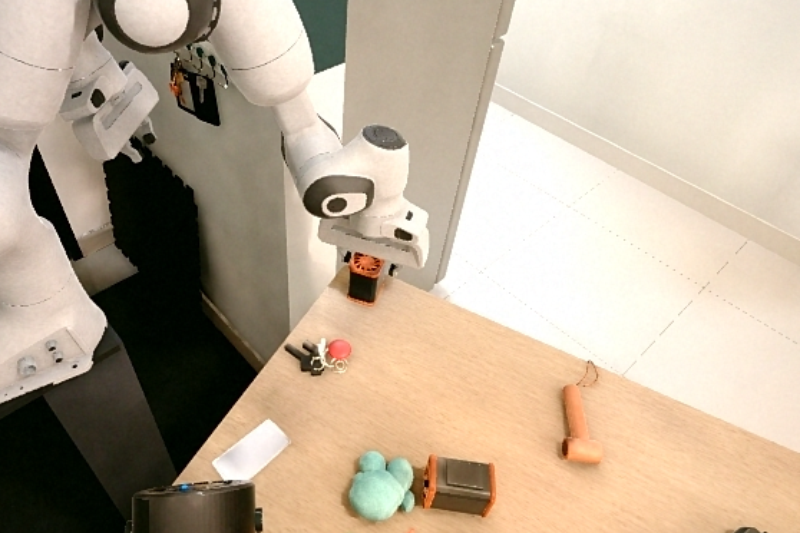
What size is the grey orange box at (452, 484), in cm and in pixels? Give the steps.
Physical size ≈ 10.0 cm
Opposite edges: (423, 480), (495, 491)
Size in the image = sqrt((495 - 423)^2 + (491 - 480)^2) = 73 px
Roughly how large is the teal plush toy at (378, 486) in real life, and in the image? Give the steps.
Physical size ≈ 9.2 cm
Opposite edges: (352, 480), (414, 495)
Size in the image = sqrt((414 - 352)^2 + (495 - 480)^2) = 64 px
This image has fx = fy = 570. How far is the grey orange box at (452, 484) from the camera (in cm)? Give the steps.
Distance from the camera = focal length * physical size / size in the image = 570 * 10.0 / 73 = 78.1 cm
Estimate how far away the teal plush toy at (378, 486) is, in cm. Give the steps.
Distance from the camera = focal length * physical size / size in the image = 570 * 9.2 / 64 = 81.9 cm
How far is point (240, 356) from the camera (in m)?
1.904
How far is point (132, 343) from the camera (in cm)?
192.3
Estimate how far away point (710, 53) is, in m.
2.195
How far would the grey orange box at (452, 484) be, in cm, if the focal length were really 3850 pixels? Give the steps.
Distance from the camera = focal length * physical size / size in the image = 3850 * 10.0 / 73 = 527.4 cm
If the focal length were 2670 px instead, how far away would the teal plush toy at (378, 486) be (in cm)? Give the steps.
Distance from the camera = focal length * physical size / size in the image = 2670 * 9.2 / 64 = 383.8 cm
